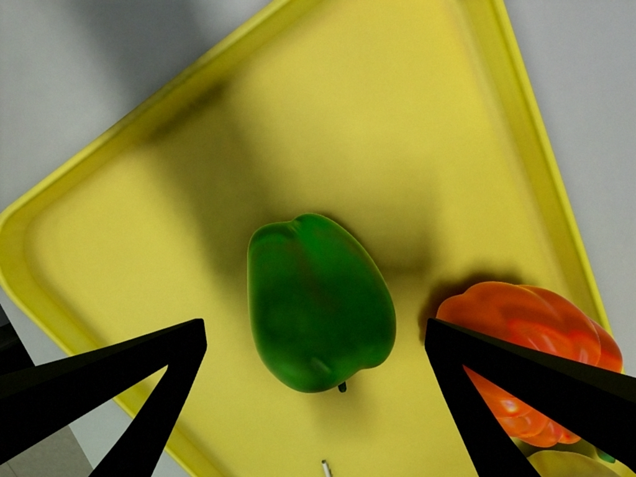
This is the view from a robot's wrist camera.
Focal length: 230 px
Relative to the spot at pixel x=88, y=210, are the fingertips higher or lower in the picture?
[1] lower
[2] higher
1
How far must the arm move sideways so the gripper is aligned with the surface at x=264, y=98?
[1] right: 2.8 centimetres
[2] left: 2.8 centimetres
2
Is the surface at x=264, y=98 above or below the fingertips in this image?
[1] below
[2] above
2
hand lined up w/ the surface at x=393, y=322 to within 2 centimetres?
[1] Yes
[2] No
2
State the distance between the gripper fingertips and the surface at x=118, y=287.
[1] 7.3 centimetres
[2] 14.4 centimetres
2
